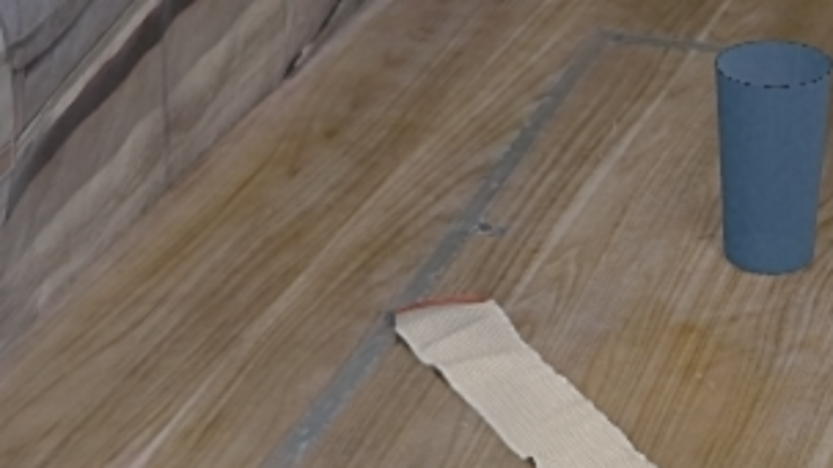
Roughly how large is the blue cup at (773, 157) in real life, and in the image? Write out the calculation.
Actual size ≈ 18.4 cm
Endpoints: (773, 41), (773, 275)
Size in pixels = 275 - 41 = 234 px
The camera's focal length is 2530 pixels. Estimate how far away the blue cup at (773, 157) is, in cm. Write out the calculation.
Distance = focal length × actual size / size in pixels = 2530 × 18.4 / 234 = 198.9 cm
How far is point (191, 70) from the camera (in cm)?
218.8
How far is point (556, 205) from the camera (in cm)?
212.5
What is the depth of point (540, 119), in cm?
228.1
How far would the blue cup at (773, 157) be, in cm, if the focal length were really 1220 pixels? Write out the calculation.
Distance = focal length × actual size / size in pixels = 1220 × 18.4 / 234 = 95.9 cm
